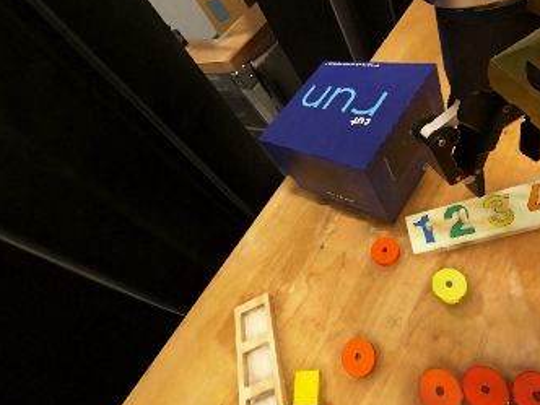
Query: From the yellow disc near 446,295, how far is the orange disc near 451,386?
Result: Approx. 8.3 centimeters.
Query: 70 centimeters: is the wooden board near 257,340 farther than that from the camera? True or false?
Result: False.
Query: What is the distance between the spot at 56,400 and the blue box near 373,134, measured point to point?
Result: Approx. 56.3 centimeters.
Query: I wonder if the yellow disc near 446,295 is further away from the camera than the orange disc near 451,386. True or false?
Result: True.
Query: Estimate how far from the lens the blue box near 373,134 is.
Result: Approx. 32.9 centimeters.
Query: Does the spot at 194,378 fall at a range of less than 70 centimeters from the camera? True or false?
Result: True.
